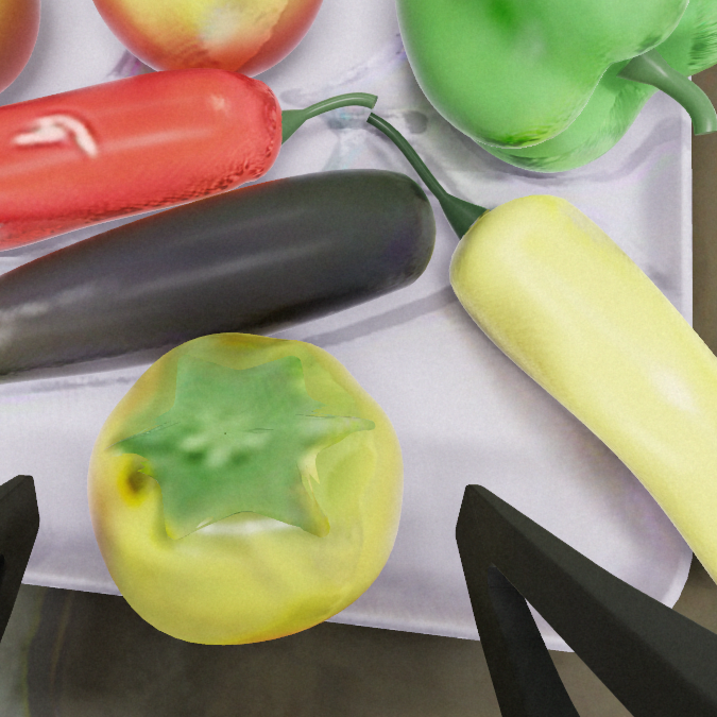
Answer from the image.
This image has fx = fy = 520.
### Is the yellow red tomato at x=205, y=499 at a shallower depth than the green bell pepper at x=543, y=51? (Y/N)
Y

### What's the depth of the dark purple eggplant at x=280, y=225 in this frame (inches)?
approx. 4.6 inches

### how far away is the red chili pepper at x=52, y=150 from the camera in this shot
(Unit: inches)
approx. 4.4 inches

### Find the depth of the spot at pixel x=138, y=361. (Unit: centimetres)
approx. 12.5 centimetres

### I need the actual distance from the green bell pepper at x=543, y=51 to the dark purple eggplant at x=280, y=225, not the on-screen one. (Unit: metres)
approx. 0.071 metres

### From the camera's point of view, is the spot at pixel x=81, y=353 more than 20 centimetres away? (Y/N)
N

